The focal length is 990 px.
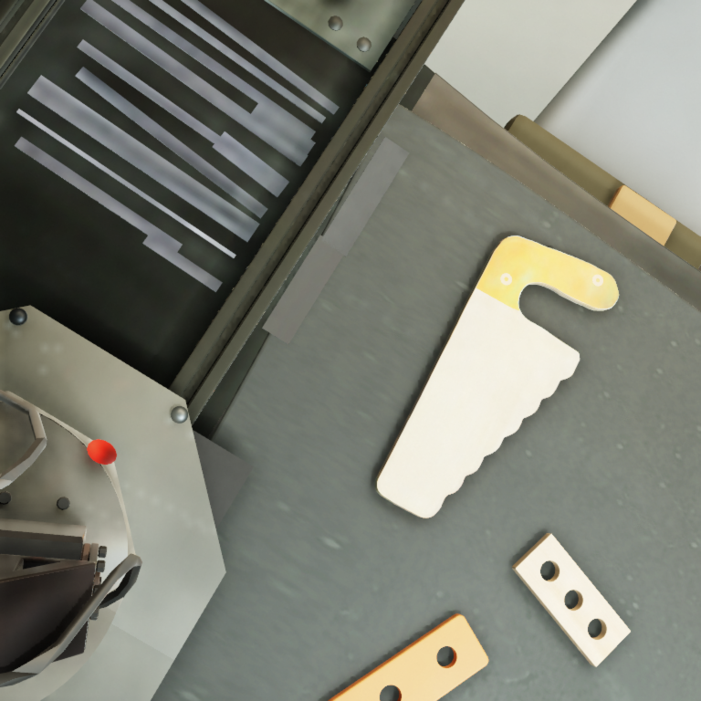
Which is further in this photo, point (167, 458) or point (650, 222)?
point (650, 222)

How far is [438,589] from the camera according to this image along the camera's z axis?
1.736 ft

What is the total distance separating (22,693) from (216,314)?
20.1 cm

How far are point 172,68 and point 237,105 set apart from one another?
0.039m

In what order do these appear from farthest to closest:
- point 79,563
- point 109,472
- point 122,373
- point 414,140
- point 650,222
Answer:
point 650,222 → point 414,140 → point 122,373 → point 109,472 → point 79,563

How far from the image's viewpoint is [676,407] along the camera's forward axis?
0.572 metres

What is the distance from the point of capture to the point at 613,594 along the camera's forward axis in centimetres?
55.1

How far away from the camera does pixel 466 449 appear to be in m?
0.534

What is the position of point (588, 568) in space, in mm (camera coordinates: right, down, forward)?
(131, 120, 549)

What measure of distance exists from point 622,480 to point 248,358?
221mm

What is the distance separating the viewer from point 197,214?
0.525 metres

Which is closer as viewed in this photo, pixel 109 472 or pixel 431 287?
pixel 109 472

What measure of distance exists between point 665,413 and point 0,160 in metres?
0.388

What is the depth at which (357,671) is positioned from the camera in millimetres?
515

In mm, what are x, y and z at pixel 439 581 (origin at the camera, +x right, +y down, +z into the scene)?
(47, 123, 530)

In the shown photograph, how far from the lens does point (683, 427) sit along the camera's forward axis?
22.51 inches

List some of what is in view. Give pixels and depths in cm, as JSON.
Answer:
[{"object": "short strip", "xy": [559, 586], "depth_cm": 53.7}, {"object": "orange strip", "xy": [417, 658], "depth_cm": 51.7}]

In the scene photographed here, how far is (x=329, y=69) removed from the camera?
21.67 inches
